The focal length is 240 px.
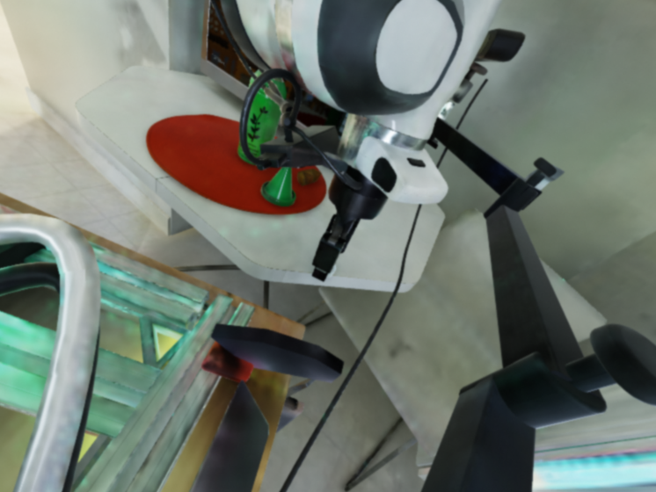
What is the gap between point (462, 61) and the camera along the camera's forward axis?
0.187 meters

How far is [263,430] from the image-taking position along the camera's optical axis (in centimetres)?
16.3

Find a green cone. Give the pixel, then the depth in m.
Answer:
[282, 179], 0.445 m

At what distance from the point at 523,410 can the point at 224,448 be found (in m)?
0.159

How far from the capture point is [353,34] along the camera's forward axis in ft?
0.401

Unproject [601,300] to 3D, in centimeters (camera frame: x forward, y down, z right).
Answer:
(73.2, 17.0, 85.2)

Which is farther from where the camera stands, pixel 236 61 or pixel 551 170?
pixel 236 61

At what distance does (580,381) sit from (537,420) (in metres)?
0.023

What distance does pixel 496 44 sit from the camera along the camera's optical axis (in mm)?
280

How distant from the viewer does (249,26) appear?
0.179 metres

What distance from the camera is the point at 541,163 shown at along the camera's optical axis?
228 mm

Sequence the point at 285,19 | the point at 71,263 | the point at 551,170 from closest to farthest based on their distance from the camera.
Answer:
the point at 71,263, the point at 285,19, the point at 551,170

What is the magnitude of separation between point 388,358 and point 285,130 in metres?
0.634

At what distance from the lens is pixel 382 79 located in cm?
14.1

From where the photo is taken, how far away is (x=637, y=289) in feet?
2.176

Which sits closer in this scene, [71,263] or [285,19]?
[71,263]

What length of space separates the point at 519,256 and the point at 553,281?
2.358 feet

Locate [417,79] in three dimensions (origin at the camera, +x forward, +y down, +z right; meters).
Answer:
(0.155, -0.108, 0.058)
